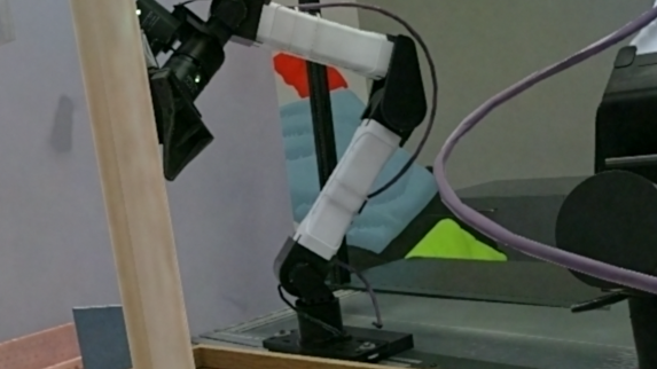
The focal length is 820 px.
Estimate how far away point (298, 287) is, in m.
1.09
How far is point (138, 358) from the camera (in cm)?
32.6
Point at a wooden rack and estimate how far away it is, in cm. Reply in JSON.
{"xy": [155, 326], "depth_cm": 32.2}
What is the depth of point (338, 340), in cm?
112.0
